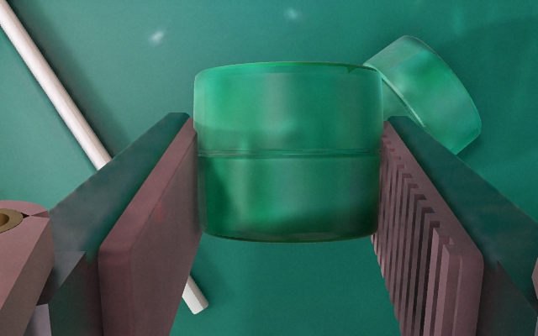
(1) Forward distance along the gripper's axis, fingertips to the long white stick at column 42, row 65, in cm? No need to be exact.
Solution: Around 6 centimeters.
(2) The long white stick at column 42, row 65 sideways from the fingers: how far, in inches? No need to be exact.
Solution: Left by 3 inches.
